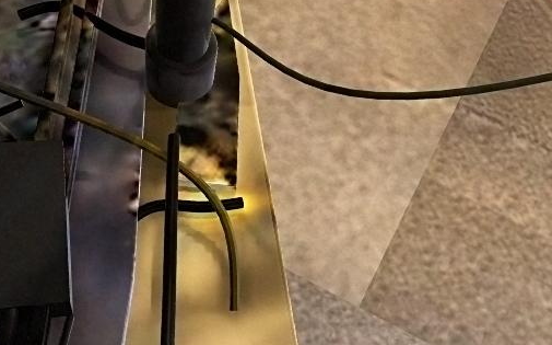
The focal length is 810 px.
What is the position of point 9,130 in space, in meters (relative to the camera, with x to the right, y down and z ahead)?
(-0.142, -0.022, 0.444)

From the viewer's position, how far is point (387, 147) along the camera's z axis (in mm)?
1383

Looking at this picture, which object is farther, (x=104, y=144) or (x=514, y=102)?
(x=514, y=102)

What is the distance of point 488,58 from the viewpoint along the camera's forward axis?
1.517 meters

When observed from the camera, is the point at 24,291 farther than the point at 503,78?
No

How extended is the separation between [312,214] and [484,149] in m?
0.344

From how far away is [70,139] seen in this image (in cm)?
42.4

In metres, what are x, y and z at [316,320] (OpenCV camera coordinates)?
(0.060, 0.220, 1.205)

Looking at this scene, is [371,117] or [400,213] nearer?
[400,213]

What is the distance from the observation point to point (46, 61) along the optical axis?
470 millimetres

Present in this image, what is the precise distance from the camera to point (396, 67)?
1475 mm

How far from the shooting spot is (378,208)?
131.9 centimetres

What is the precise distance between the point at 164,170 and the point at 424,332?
847 millimetres

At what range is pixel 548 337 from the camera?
1240 millimetres

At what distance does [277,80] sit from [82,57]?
98.3cm

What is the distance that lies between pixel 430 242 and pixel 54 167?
0.963 metres

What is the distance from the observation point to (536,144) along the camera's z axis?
4.691ft
